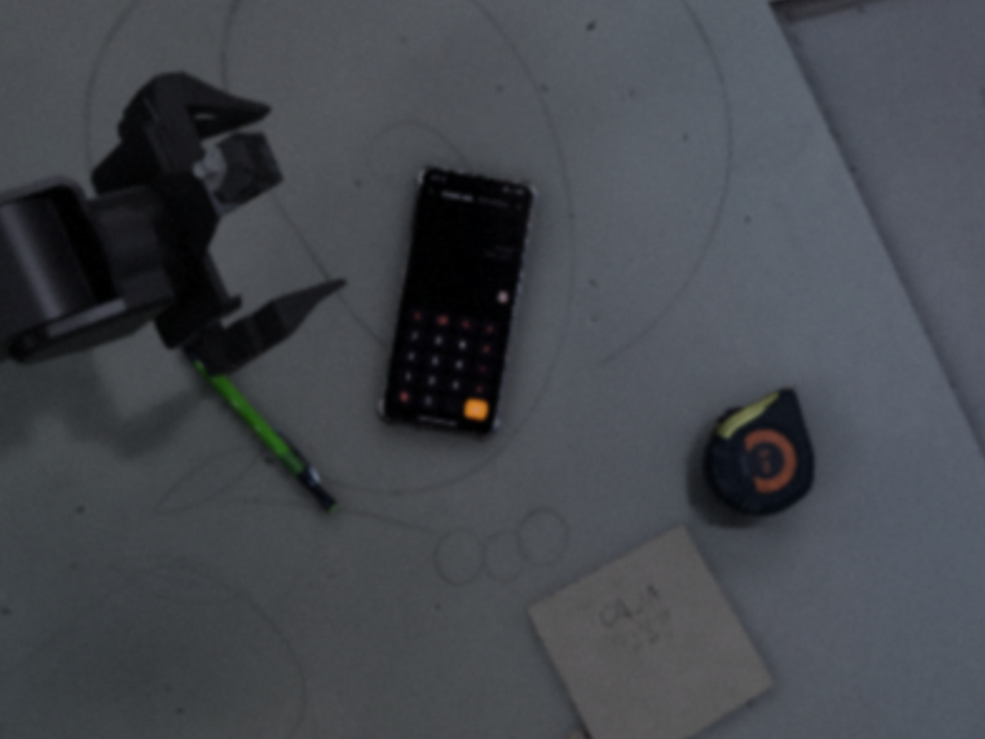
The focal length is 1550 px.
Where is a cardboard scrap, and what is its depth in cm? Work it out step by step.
Location: (647, 652)
Endpoints: (601, 566), (694, 733)
Size in pixels = sqrt((694 - 601)^2 + (733 - 566)^2) = 191 px
Real size ≈ 12.0 cm
Distance from the camera = focal length * real size / size in pixels = 1550 * 12.0 / 191 = 97.4 cm
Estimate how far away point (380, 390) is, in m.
0.975
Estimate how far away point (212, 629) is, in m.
0.967
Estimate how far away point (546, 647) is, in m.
0.973
